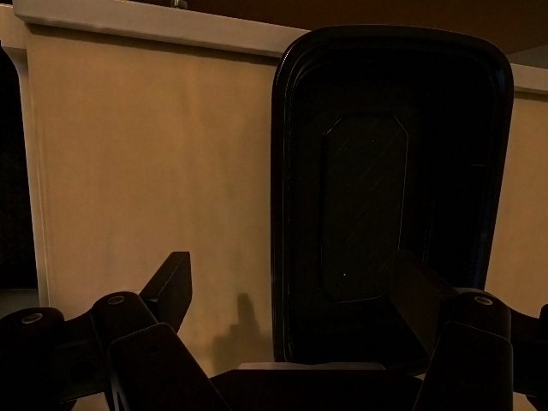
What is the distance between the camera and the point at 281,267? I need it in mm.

Around 175mm

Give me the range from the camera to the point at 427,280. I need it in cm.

Around 9.5cm

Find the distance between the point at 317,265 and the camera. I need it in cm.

Around 22.5cm

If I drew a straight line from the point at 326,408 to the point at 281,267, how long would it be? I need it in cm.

Around 12.4cm

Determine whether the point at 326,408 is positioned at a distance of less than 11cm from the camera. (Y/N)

Y

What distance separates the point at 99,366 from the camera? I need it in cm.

Around 7.5cm

